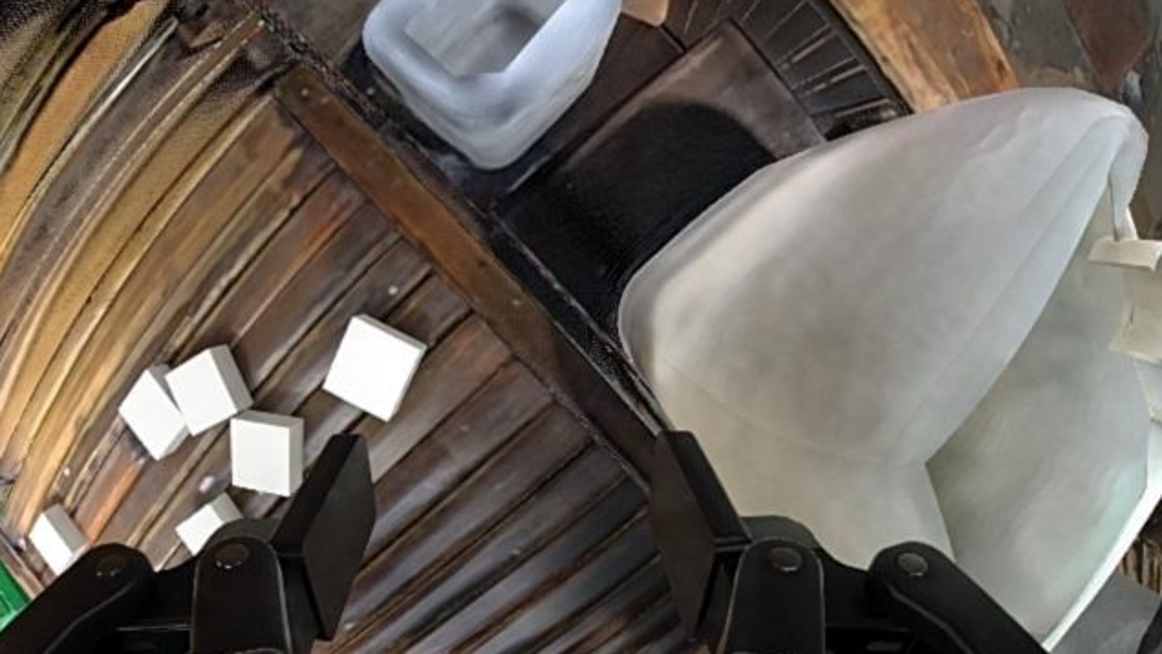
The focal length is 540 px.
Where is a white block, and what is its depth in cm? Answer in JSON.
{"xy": [381, 385], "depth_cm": 32.1}
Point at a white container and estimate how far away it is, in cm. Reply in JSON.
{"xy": [520, 22], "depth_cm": 80.8}
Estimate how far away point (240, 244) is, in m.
0.330
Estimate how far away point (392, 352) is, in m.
0.318
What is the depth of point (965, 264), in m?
0.126
